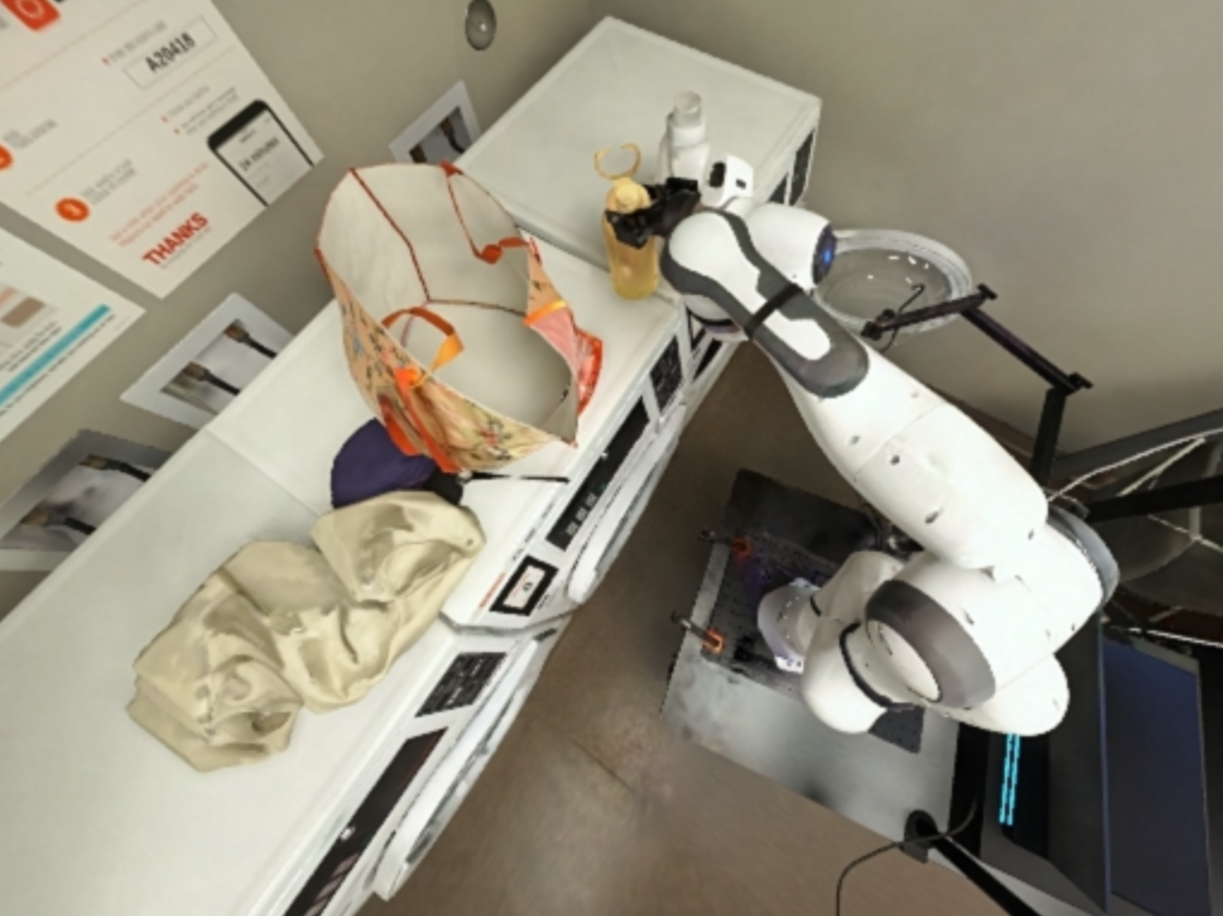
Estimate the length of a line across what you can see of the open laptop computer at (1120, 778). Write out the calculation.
Physical size ≈ 33.9 cm
Edges: (1005, 785), (1203, 773)
Size in the image = √((1203 − 1005)² + (785 − 773)²) = 198 px
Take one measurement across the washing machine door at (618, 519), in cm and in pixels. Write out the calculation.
Physical size ≈ 56.6 cm
Edges: (570, 596), (685, 413)
Size in the image = √((685 − 570)² + (596 − 413)²) = 216 px
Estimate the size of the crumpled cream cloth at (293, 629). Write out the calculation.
Physical size ≈ 50.3 cm
Edges: (172, 751), (432, 491)
Size in the image = √((432 − 172)² + (751 − 491)²) = 368 px
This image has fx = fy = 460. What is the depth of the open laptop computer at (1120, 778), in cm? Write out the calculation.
Distance = focal length × physical size / size in the image = 460 × 33.9 / 198 = 78.8 cm
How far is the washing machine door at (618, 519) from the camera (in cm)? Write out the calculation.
Distance = focal length × physical size / size in the image = 460 × 56.6 / 216 = 120.5 cm
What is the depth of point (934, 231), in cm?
140.4
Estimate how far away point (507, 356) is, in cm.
90.2
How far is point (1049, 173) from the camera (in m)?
1.13
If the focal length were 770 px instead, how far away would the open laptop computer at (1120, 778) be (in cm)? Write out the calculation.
Distance = focal length × physical size / size in the image = 770 × 33.9 / 198 = 131.8 cm
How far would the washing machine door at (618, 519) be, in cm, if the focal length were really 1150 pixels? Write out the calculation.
Distance = focal length × physical size / size in the image = 1150 × 56.6 / 216 = 301.3 cm
